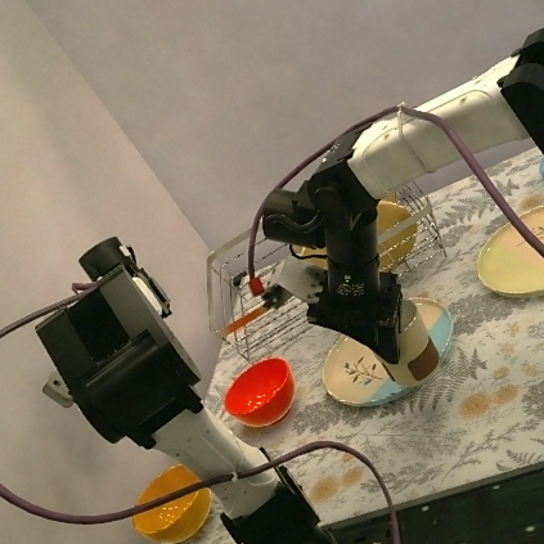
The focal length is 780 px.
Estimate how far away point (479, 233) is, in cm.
126.8
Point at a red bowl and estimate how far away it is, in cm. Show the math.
Location: (260, 389)
Endpoints: (238, 420), (290, 368)
Apparent size = √((290 - 238)² + (420 - 368)²) = 74 px
Real size ≈ 10.3 cm
Depth = focal length · real size / apparent size = 780 · 10.3 / 74 = 108.6 cm
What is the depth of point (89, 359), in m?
0.65
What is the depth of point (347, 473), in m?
0.98
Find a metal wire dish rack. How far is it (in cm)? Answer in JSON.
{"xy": [246, 319], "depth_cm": 121.2}
